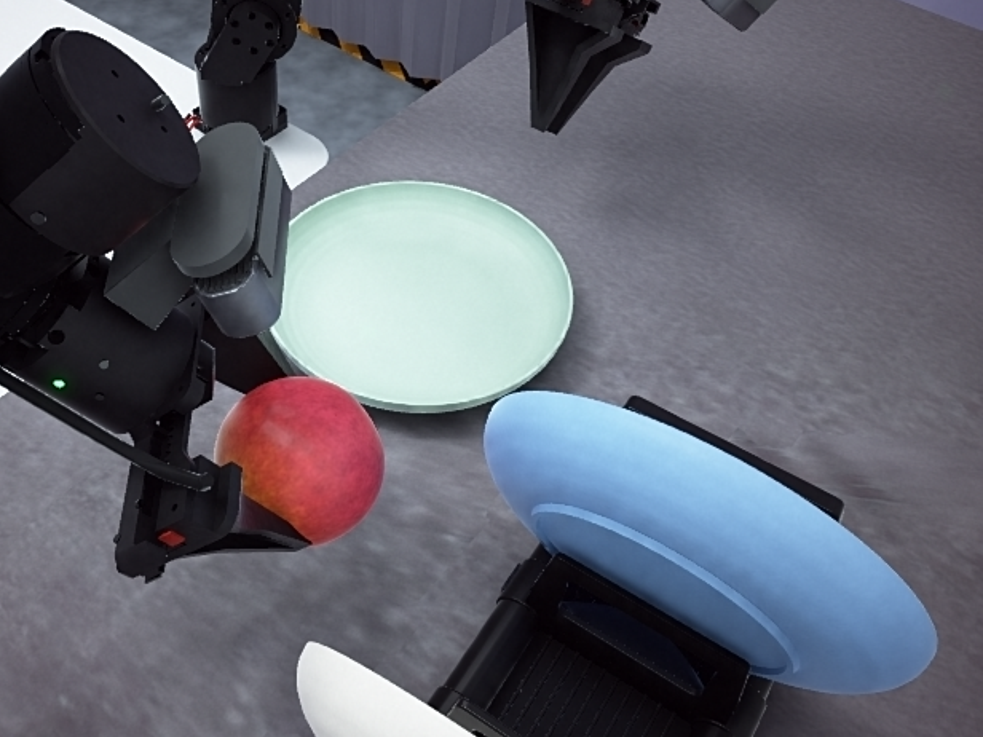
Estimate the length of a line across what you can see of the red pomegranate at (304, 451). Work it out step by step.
Physical size ≈ 7.5 cm
Endpoints: (247, 394), (366, 513)
Size in the image = sqrt((366 - 247)^2 + (513 - 394)^2) = 168 px
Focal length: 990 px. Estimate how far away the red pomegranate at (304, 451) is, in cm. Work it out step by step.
Distance from the camera = focal length * physical size / size in the image = 990 * 7.5 / 168 = 44.2 cm
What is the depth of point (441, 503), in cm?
57.0
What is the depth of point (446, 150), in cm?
77.7
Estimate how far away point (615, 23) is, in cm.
61.2
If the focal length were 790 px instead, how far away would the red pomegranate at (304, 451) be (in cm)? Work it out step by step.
Distance from the camera = focal length * physical size / size in the image = 790 * 7.5 / 168 = 35.3 cm
